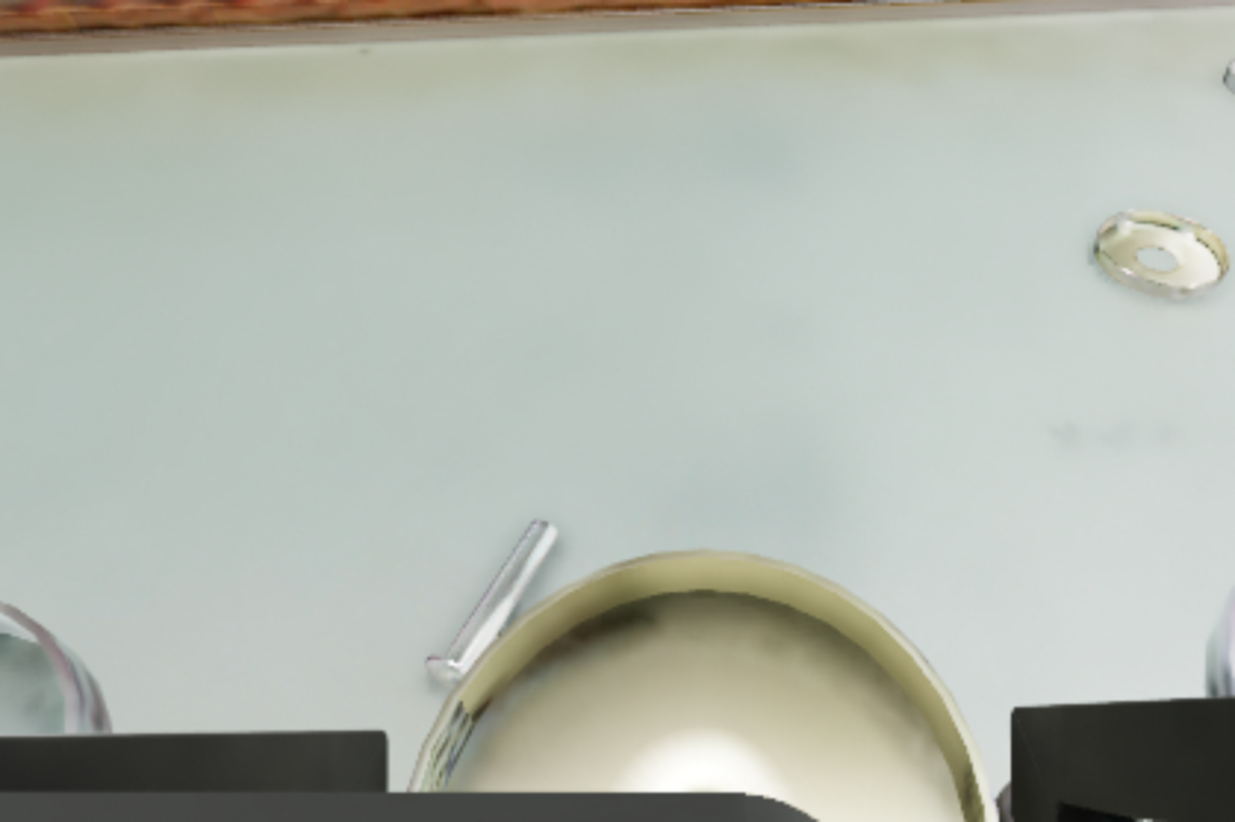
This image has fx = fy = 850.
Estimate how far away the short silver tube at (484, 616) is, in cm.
29.9
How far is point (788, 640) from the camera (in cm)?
11.5
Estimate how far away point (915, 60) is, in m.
0.617
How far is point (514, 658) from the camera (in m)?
0.110
